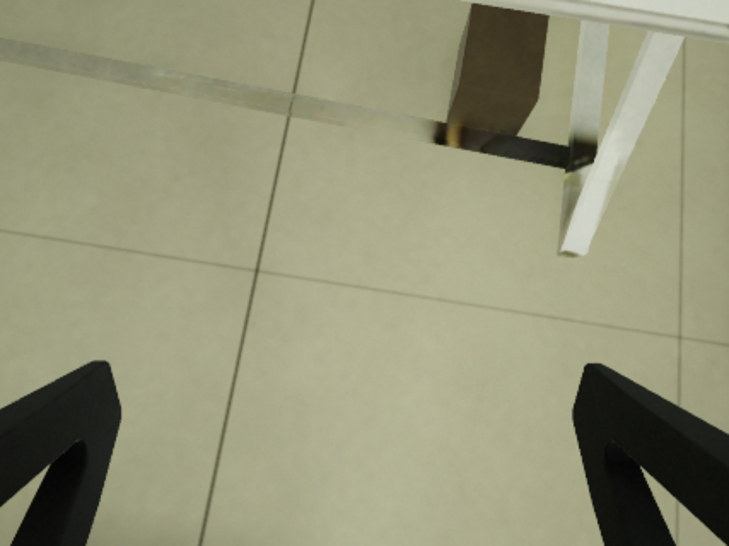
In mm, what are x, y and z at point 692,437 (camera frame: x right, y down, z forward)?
(44, 22, 79)

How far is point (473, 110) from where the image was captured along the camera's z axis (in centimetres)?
111.6

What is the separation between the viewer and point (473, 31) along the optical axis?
1.08 meters

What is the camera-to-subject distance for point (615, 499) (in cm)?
9.9

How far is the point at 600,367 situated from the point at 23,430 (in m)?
0.09

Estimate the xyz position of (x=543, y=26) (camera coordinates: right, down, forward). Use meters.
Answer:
(0.334, -0.459, 1.087)

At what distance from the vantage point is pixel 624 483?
0.328 feet

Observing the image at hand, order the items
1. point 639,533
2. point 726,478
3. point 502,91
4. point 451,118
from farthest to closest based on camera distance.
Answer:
point 451,118, point 502,91, point 639,533, point 726,478

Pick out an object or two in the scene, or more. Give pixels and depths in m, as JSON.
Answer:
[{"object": "brown box", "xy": [507, 65], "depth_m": 1.063}]

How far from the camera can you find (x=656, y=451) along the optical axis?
0.282 feet

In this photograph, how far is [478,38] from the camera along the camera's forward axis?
1.07 m

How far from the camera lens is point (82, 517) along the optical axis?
0.327 feet

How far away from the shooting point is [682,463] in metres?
0.08

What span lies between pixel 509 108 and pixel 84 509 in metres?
1.09

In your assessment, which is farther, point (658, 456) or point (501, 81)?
point (501, 81)

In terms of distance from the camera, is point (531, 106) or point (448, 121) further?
point (448, 121)

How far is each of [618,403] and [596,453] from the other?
1.4 cm

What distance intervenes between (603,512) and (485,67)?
1059 millimetres
